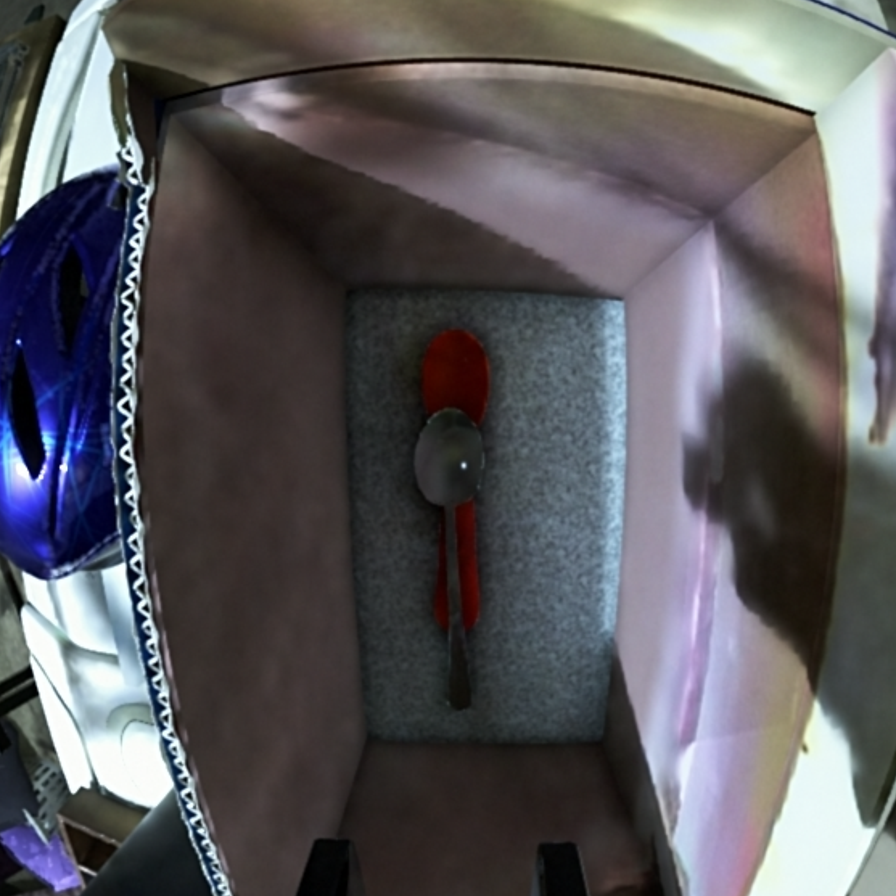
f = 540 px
Q1. The point at 731,525 is to the right of the end effector, true? Yes or no?
A1. yes

Q2. Check whether the end effector's approach axis comes within 25 millimeters of the metal spoon at 451,460. Yes or no?
A2. no

Q3. Up or down in my own frame, to aim at the orange-red spoon at 451,353?
A3. To point straight at the orange-red spoon at 451,353, the robot's hand shifts in its camera picture up.

Q4. Which gripper-frame move puts the fingers right at the point at 634,457?
A4. I can touch the point at 634,457 with my fingertips by moving 90 millimeters to the right, 54 millimeters up and 205 millimeters forward.

Q5. Vertical misalignment, gripper frame, to the point at 731,525: how much and which way?
A5. Measured in the wrist cam image, the point at 731,525's vertical distance from the end effector's aim line is 45 millimeters up.

